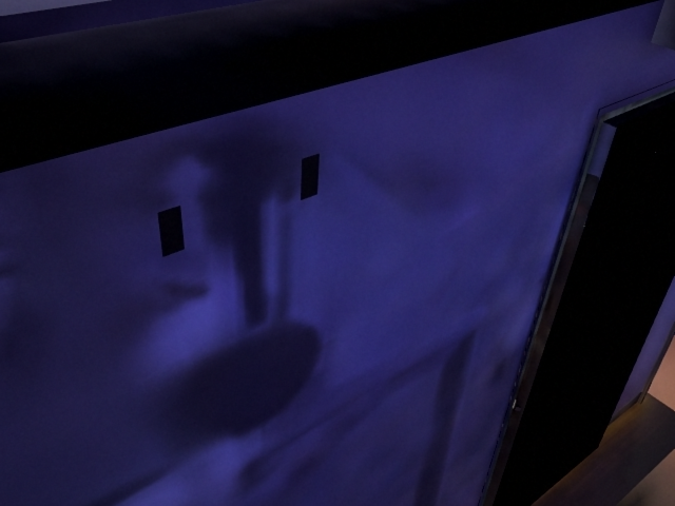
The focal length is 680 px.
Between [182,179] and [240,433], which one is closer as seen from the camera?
[182,179]

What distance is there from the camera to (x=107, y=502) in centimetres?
130.8

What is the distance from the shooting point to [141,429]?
49.94 inches

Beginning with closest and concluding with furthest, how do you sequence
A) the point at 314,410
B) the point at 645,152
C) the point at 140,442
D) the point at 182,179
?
the point at 182,179, the point at 140,442, the point at 314,410, the point at 645,152

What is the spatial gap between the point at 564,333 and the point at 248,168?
5.203 ft

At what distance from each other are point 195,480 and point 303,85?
102.2 cm

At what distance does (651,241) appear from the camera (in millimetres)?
2440

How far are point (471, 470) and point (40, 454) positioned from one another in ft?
5.989

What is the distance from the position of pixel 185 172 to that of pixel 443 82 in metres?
0.568

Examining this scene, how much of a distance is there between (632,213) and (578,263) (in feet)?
0.887

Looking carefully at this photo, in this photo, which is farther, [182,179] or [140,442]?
[140,442]

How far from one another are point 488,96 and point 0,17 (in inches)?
38.65

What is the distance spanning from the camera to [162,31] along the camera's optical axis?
33.41 inches

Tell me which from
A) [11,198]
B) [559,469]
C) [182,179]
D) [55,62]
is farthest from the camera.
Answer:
[559,469]

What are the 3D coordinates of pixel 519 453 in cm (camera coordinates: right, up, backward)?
(72.0, -79.5, -268.7)

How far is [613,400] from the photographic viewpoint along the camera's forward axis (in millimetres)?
3221

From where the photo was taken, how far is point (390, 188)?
4.559 ft

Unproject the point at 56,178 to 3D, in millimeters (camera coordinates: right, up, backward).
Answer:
(-377, 100, -911)

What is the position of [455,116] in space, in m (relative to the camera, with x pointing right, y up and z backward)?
(0.244, 0.283, -1.409)

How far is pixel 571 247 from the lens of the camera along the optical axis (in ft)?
6.811

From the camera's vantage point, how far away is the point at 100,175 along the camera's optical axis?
0.951 metres

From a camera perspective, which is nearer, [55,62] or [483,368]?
[55,62]

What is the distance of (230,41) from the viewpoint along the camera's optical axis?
0.832m
